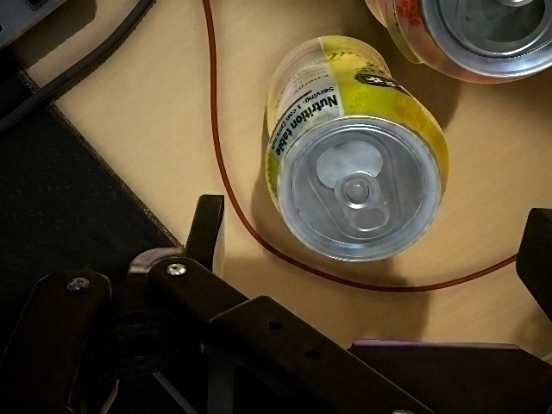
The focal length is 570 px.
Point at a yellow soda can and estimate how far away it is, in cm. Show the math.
Position in the image: (345, 130)
Edge pixels: (277, 211), (412, 95)
Span in the image = sqrt((412 - 277)**2 + (211 - 95)**2) = 178 px
Actual span ~ 5.8 cm
Distance = focal length * actual span / span in the image = 570 * 5.8 / 178 = 18.6 cm
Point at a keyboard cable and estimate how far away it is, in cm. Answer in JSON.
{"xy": [101, 51], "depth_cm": 27.6}
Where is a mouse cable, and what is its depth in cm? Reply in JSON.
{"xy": [221, 166], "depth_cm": 30.7}
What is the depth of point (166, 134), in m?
0.303
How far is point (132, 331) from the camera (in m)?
0.111
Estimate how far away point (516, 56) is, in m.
0.169
